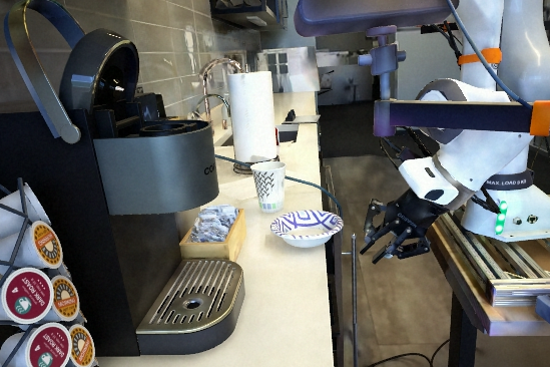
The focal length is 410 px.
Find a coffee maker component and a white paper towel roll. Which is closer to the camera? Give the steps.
Coffee maker component: at (203, 286), depth ≈ 63.6 cm
White paper towel roll: at (257, 131), depth ≈ 134.0 cm
Depths: 63.6 < 134.0
Closer: coffee maker component
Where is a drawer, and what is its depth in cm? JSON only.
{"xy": [330, 279], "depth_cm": 93.5}
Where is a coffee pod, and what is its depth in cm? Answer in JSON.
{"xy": [44, 346], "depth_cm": 39.8}
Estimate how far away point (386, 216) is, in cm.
72.1
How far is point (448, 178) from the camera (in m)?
0.627
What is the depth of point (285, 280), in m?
0.721
